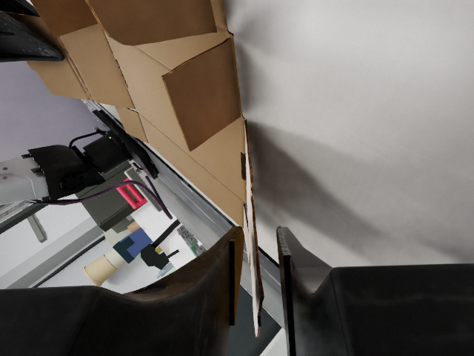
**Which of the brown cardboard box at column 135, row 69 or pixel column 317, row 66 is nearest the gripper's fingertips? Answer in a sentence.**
It's pixel column 317, row 66.

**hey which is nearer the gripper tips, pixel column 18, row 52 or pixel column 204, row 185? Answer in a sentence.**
It would be pixel column 204, row 185.

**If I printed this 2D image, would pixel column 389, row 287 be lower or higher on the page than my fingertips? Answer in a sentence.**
Pixel column 389, row 287 is lower in the 2D image.

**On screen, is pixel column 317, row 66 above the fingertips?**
Yes.

